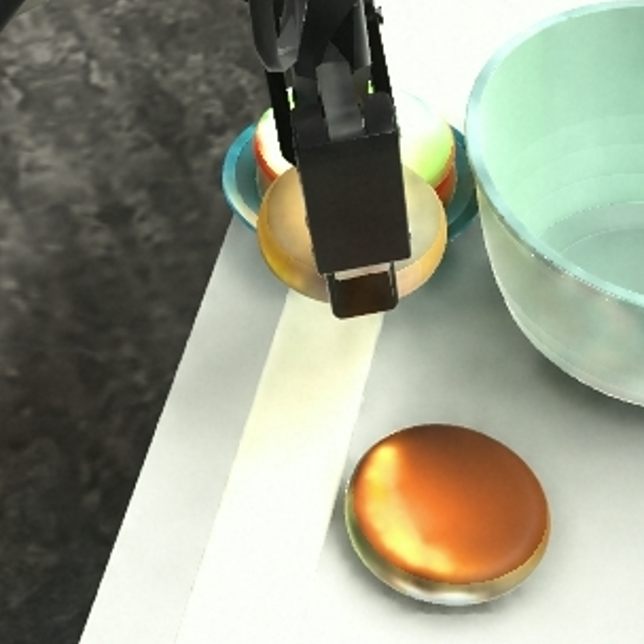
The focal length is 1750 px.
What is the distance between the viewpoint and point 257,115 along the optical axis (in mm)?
1962

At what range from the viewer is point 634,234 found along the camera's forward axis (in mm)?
668

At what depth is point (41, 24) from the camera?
206.2 cm

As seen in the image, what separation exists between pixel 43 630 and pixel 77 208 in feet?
1.741

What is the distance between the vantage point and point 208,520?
0.564 m

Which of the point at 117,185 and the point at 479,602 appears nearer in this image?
the point at 479,602

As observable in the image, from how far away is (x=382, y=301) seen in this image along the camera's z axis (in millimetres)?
548

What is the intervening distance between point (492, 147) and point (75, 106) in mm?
1391

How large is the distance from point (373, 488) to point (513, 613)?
5.8 cm

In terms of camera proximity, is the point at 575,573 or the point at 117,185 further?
the point at 117,185

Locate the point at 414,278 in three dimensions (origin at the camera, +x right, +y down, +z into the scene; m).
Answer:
(0.029, -0.014, 0.555)

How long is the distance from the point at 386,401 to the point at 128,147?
4.416 ft

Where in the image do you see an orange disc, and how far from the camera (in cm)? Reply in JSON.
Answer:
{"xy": [488, 541], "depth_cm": 54.4}

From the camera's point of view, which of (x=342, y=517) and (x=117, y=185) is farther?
(x=117, y=185)

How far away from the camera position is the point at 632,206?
2.205 feet

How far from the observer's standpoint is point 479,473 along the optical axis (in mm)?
563

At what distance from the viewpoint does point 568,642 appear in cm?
53.8

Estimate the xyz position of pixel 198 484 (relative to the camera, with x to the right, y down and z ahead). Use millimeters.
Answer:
(-41, 53, 574)
